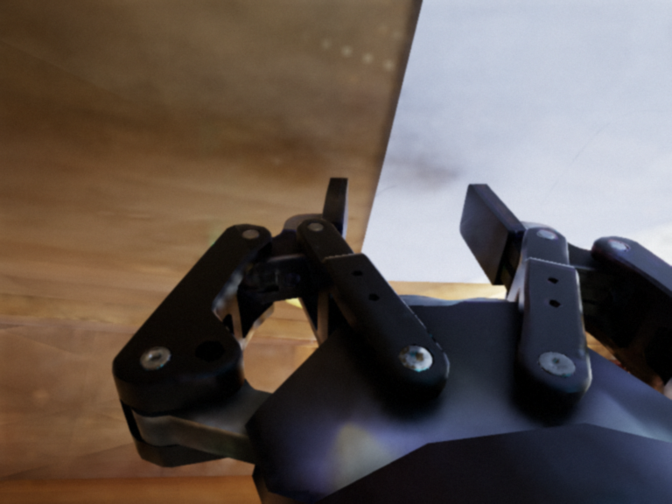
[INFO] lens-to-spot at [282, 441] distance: 70mm
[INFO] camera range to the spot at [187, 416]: 80mm
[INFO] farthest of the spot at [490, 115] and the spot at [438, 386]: The spot at [490, 115]
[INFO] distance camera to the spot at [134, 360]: 80mm
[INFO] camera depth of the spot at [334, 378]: 81mm
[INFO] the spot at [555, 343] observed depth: 82mm
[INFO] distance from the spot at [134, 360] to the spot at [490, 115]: 123mm
